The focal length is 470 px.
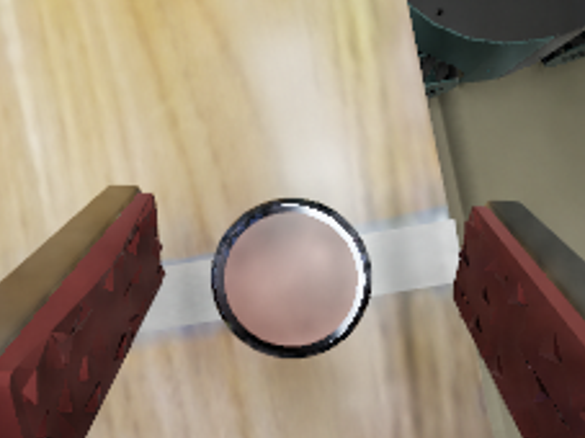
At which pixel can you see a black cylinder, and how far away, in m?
(295,284), 0.054 m

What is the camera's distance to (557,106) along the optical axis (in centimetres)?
102.7

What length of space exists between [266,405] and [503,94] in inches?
41.48

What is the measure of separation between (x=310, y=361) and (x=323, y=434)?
0.020m

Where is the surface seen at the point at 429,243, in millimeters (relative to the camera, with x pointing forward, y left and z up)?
(131, -37, -7)

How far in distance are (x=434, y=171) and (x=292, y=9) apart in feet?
0.196

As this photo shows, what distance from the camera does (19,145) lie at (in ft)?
0.433

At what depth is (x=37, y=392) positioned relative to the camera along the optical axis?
0.039 metres

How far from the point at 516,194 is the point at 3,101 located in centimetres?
105.2

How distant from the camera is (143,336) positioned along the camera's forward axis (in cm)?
13.1

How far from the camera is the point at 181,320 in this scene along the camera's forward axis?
0.430ft

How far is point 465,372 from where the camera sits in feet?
0.430

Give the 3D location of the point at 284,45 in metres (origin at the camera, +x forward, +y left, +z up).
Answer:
(0.132, 0.003, 0.048)

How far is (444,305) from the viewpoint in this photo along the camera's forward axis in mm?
131

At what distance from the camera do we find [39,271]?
0.049 meters
